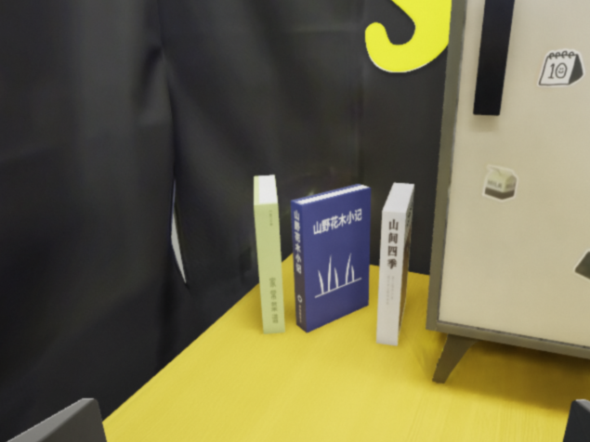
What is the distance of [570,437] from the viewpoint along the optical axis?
0.10 meters

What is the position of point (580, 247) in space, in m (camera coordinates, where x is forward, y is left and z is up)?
(0.614, -0.359, -0.033)

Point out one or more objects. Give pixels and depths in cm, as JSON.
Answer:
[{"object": "dark blue book", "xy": [329, 276], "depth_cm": 92.1}, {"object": "white book", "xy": [396, 303], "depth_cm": 85.2}, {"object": "green book", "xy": [268, 232], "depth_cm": 85.4}]

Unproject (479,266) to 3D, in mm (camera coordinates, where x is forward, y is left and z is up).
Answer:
(673, -254, -62)

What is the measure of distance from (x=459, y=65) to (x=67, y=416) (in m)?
0.59

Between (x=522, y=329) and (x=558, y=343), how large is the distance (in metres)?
0.05

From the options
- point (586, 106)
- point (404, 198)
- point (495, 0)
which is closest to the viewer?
point (495, 0)

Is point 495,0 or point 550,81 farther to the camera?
point 550,81

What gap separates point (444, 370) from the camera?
776 mm

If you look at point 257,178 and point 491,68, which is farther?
point 257,178

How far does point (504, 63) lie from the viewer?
1.764 feet

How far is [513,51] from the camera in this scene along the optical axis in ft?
1.84

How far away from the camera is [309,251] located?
0.88 meters

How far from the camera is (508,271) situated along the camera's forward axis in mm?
661

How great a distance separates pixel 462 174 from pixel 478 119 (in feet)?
0.24

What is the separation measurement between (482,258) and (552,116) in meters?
0.20

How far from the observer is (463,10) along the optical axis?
22.08 inches

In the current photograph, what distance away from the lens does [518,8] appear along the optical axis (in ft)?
1.78
